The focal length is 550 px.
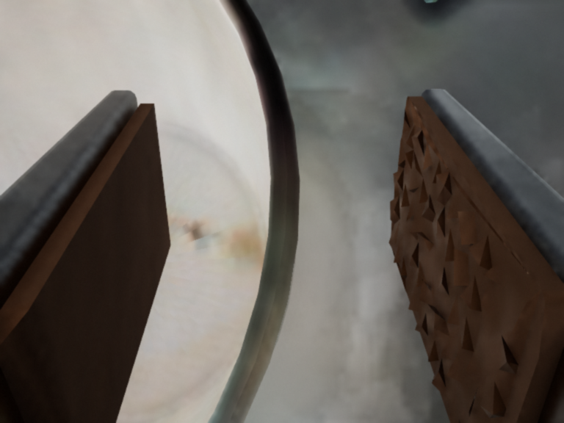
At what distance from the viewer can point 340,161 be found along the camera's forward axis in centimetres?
16.6

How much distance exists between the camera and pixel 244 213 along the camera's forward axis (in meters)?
0.167

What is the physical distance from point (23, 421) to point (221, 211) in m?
0.126

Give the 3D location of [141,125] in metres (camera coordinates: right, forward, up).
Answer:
(-0.018, 0.071, 0.011)

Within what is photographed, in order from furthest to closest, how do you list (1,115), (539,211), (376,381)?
(1,115), (376,381), (539,211)

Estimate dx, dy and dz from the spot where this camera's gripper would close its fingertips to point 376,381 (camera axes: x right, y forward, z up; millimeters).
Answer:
(26, 63, -52)

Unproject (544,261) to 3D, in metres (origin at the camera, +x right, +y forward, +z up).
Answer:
(0.020, 0.043, -0.004)

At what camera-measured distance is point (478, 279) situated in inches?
2.01

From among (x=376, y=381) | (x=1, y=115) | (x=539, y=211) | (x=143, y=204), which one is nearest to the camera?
(x=539, y=211)

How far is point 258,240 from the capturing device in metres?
0.164

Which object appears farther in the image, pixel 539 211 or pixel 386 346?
pixel 386 346

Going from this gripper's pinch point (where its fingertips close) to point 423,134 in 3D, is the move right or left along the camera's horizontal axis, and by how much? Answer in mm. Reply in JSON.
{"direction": "right", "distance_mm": 19}

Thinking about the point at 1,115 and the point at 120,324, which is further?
the point at 1,115

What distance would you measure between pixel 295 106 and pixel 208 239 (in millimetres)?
50

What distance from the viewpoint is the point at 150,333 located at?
6.54 inches

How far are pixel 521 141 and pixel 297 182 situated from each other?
0.094m

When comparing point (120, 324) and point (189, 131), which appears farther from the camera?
point (189, 131)

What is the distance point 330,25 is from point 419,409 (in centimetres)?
11.8

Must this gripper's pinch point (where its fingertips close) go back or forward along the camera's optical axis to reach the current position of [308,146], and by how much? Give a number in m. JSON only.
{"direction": "forward", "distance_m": 0.084}

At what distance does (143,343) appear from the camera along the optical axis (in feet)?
0.545

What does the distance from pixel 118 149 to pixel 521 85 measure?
0.130m

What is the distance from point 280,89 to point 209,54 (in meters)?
0.054

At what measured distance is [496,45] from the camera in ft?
0.529

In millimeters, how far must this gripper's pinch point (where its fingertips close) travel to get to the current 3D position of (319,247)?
78

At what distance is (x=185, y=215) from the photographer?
0.172 m

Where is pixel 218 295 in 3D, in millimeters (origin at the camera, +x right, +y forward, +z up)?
(-19, 163, -25)

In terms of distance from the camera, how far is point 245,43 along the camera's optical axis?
0.093 metres
